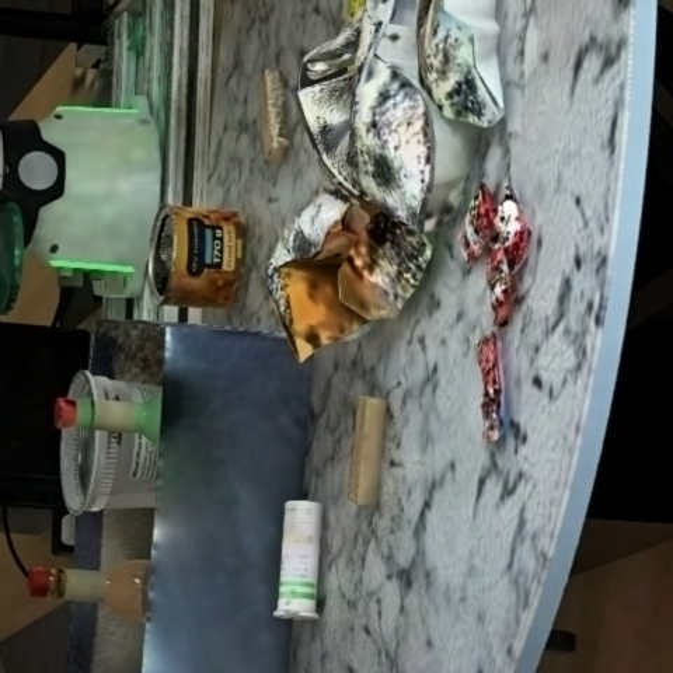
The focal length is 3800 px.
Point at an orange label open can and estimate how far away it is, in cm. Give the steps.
Position in the image: (189, 257)
Endpoints: (194, 308), (200, 208)
Apparent span = √((200 − 194)² + (308 − 208)²) = 100 px
Physical span ≈ 8.3 cm
Distance = focal length × physical span ÷ apparent span = 3800 × 8.3 ÷ 100 = 315.4 cm
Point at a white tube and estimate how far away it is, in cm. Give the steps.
Position in the image: (304, 555)
Endpoints: (297, 598), (304, 500)
Apparent span = √((304 − 297)² + (598 − 500)²) = 98 px
Physical span ≈ 7.4 cm
Distance = focal length × physical span ÷ apparent span = 3800 × 7.4 ÷ 98 = 286.9 cm
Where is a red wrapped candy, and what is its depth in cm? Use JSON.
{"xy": [467, 239], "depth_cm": 254.9}
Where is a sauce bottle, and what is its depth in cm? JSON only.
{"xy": [125, 581], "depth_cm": 299.2}
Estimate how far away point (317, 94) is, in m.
2.71
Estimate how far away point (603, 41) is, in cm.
234.2
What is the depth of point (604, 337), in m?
2.32
